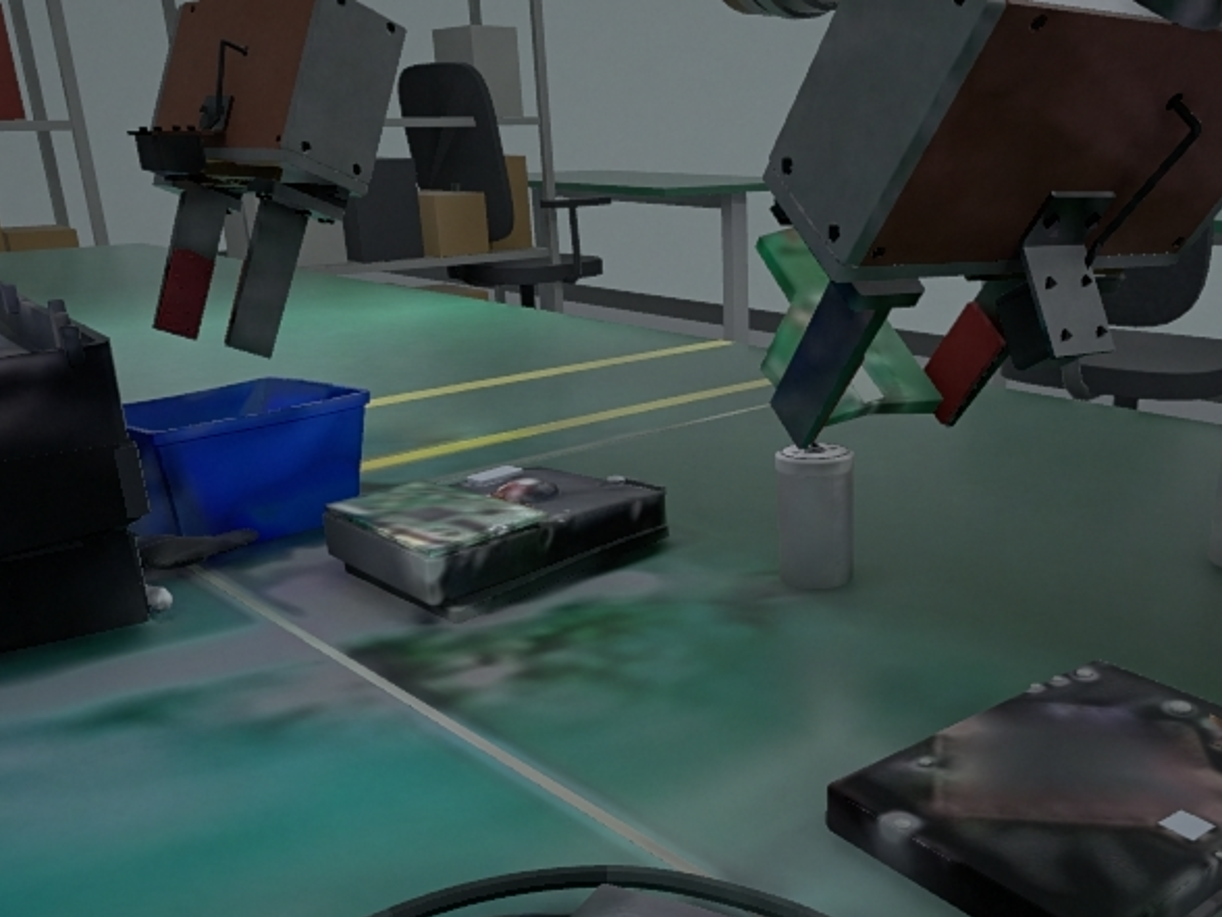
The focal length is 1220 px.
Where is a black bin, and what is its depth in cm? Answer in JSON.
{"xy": [61, 574], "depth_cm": 49.8}
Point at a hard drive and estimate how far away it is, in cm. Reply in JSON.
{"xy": [1100, 836], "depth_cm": 33.6}
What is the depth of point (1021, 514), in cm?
65.7
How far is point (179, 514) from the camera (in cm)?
59.1
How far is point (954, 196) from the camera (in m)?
0.322
